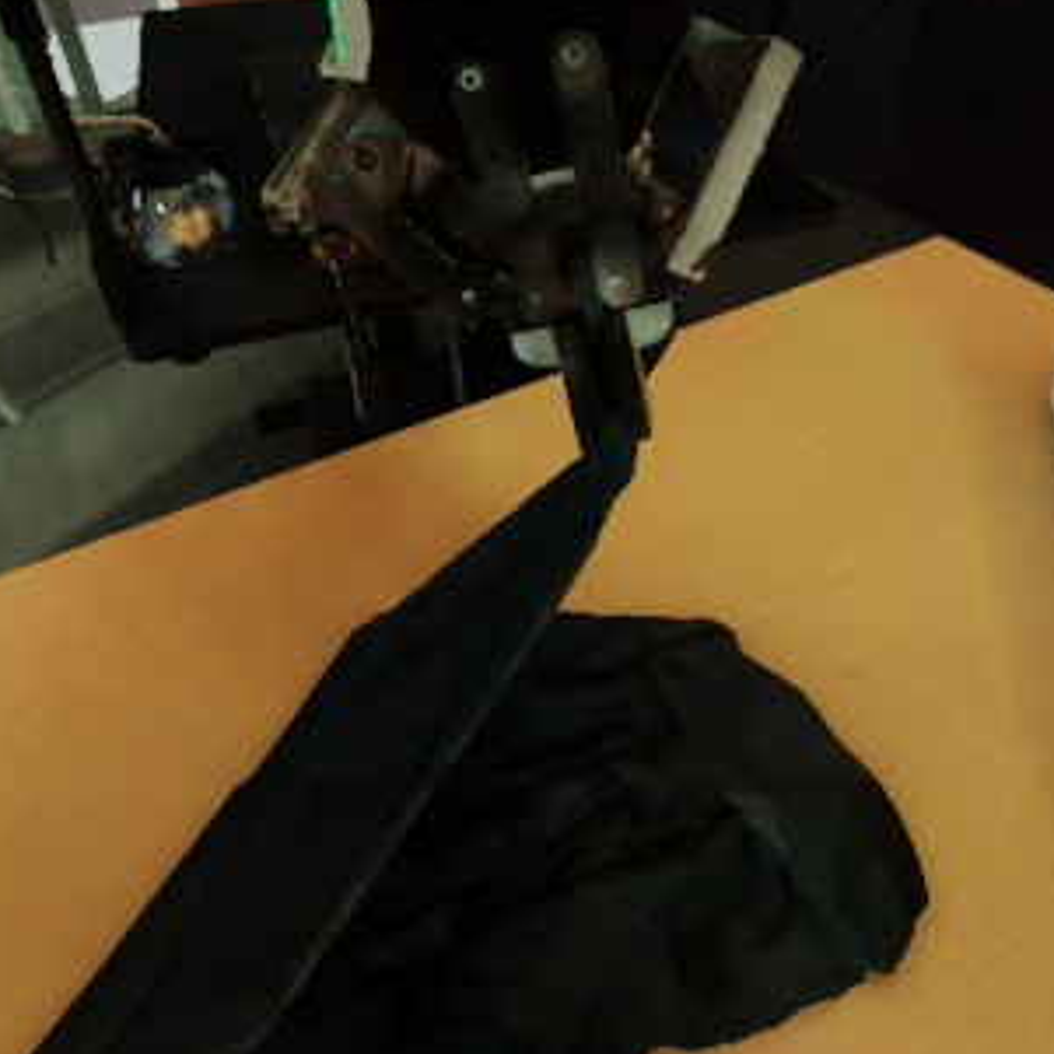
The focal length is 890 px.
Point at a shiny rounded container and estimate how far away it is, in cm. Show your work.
Position in the image: (169, 232)
Edge pixels: (133, 224), (233, 199)
Span in pixels = √((233 − 133)² + (224 − 199)²) = 103 px
Real span ≈ 8.0 cm
Distance = focal length × real span ÷ span in pixels = 890 × 8.0 ÷ 103 = 69.1 cm
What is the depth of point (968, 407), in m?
0.614
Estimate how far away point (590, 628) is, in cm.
46.6
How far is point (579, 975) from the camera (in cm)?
33.4
